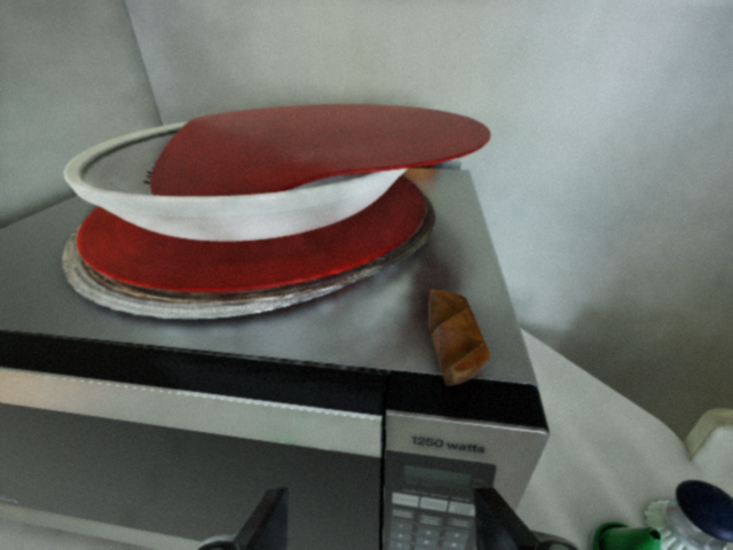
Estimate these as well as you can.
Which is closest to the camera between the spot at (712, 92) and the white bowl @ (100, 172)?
The white bowl @ (100, 172).
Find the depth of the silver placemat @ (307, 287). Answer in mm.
280mm.
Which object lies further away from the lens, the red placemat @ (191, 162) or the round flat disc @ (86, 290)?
The red placemat.
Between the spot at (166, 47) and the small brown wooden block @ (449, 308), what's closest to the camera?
The small brown wooden block @ (449, 308).
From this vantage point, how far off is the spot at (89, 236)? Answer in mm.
347mm.
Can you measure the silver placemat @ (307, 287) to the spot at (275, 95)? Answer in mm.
463mm.
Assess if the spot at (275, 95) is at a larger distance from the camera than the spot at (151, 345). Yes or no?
Yes.
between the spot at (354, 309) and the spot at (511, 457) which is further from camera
The spot at (354, 309).
